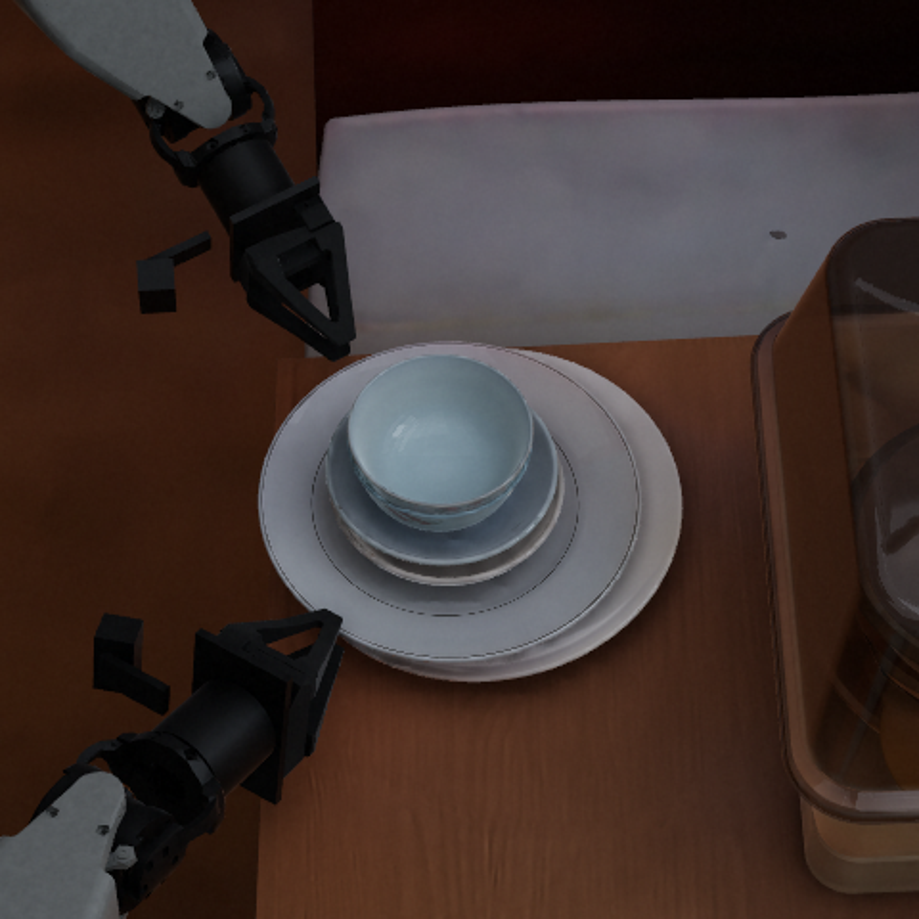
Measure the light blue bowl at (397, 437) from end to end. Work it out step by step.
Actual span ≈ 11.6 cm
Edge pixels: (348, 434), (534, 434)
Span in the image = 534 - 348 = 186 px
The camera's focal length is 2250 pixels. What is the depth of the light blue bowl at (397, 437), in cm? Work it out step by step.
Distance = focal length · actual span / span in the image = 2250 · 11.6 / 186 = 140.3 cm
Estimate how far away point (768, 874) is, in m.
1.356
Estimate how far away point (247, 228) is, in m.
1.505
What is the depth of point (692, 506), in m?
1.509
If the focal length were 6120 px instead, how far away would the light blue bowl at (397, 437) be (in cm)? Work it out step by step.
Distance = focal length · actual span / span in the image = 6120 · 11.6 / 186 = 381.7 cm
